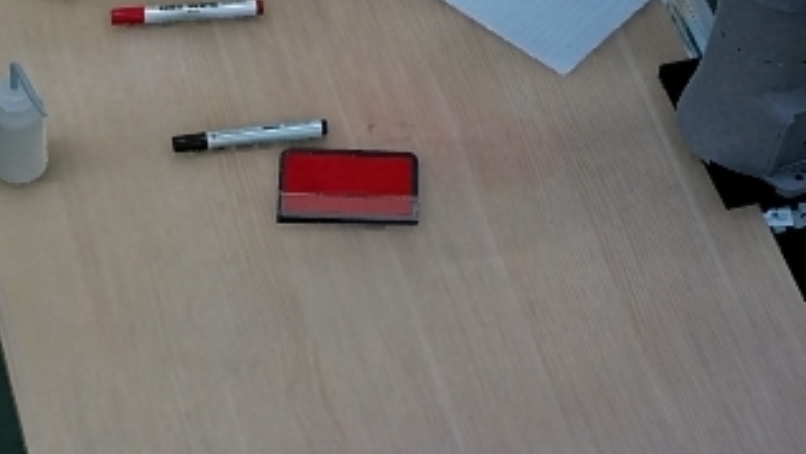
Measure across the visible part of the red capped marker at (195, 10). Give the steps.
True span: about 11.6 cm
Edges: (144, 14), (263, 6)
Span in the image = sqrt((263 - 144)^2 + (14 - 6)^2) = 119 px
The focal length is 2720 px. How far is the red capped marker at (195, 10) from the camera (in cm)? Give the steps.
Distance = focal length * true span / span in the image = 2720 * 11.6 / 119 = 265.1 cm
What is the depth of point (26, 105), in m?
2.459
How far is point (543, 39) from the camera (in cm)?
263.8
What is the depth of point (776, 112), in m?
2.450
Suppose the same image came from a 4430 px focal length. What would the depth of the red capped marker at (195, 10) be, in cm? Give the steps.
Distance = focal length * true span / span in the image = 4430 * 11.6 / 119 = 431.8 cm
